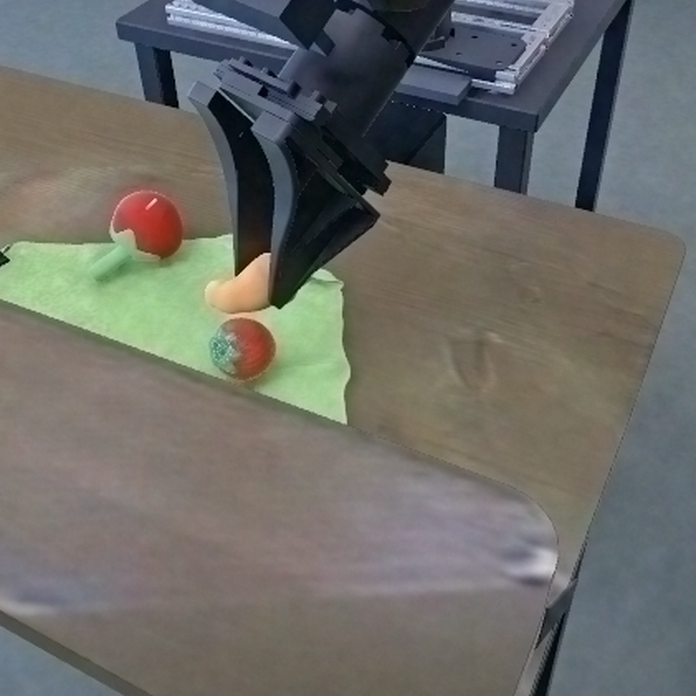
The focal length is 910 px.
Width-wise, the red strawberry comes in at 0.041 m.
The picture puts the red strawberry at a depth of 0.561 m.
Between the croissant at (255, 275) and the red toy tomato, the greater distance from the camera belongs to the red toy tomato.
